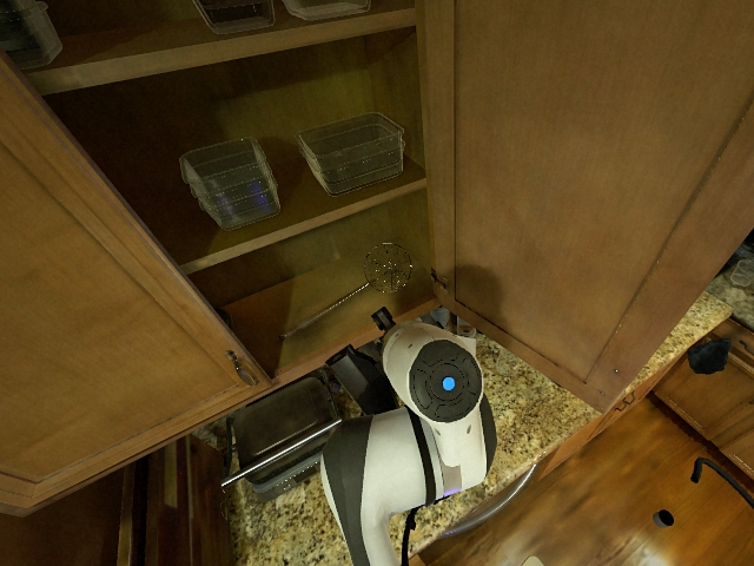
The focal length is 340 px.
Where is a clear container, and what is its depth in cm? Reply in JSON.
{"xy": [361, 140], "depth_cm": 71.7}
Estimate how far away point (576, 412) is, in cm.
114.9
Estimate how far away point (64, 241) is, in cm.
39.4
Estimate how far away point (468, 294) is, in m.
0.757
